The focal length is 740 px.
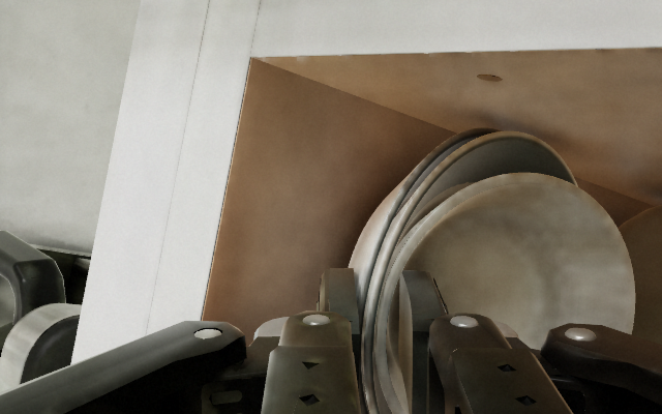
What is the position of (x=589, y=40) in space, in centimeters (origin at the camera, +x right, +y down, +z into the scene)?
(3.7, -2.4, 10.5)

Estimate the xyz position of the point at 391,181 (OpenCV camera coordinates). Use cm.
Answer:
(1.6, -0.7, 19.6)

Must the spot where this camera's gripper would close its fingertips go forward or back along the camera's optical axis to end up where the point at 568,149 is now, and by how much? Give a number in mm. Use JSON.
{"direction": "forward", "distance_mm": 34}

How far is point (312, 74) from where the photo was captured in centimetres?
16.3

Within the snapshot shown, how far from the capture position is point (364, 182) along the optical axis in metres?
0.189

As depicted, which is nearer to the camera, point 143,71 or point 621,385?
point 621,385

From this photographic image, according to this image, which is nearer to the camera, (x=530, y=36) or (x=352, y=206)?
(x=530, y=36)

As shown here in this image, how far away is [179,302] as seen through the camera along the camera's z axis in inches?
6.39

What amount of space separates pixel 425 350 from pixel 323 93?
7.0 centimetres

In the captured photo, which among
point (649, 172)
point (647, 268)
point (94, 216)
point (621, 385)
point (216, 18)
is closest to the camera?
point (621, 385)

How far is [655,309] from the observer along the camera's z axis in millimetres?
228

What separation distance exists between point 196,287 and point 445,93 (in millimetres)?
68

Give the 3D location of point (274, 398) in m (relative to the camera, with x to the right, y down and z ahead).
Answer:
(-0.007, 0.023, 0.087)

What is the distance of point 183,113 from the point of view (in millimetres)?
171

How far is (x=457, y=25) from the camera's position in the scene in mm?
121

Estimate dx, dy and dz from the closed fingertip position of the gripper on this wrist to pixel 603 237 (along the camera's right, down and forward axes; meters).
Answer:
(0.055, -0.017, 0.004)

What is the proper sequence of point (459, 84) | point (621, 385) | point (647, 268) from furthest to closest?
point (647, 268) → point (459, 84) → point (621, 385)

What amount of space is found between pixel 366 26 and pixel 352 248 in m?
0.069

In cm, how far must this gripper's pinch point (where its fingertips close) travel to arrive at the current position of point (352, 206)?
2.9

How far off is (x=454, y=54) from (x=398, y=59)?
14 mm

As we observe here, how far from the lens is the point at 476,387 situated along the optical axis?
9.1 centimetres

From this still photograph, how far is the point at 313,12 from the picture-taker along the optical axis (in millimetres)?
145

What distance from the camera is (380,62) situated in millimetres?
139

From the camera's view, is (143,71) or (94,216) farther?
(94,216)

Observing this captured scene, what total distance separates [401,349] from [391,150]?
5.5 cm

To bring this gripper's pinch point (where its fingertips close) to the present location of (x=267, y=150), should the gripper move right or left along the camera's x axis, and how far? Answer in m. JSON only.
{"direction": "left", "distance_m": 0.024}

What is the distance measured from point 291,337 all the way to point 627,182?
182 mm
